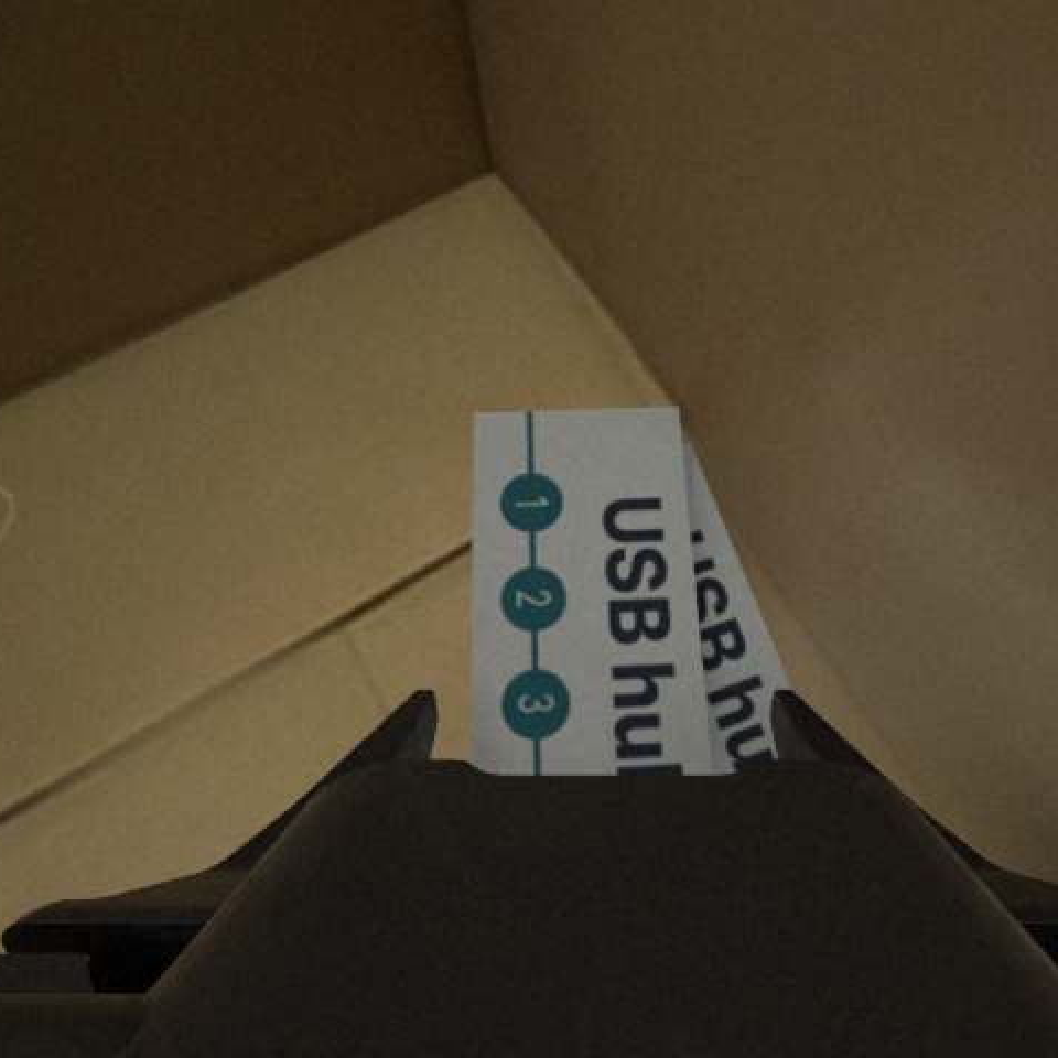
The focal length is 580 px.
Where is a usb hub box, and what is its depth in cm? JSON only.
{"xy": [594, 481], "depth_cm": 18.7}
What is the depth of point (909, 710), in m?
0.20
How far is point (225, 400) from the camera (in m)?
0.25
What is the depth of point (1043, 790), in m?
0.16
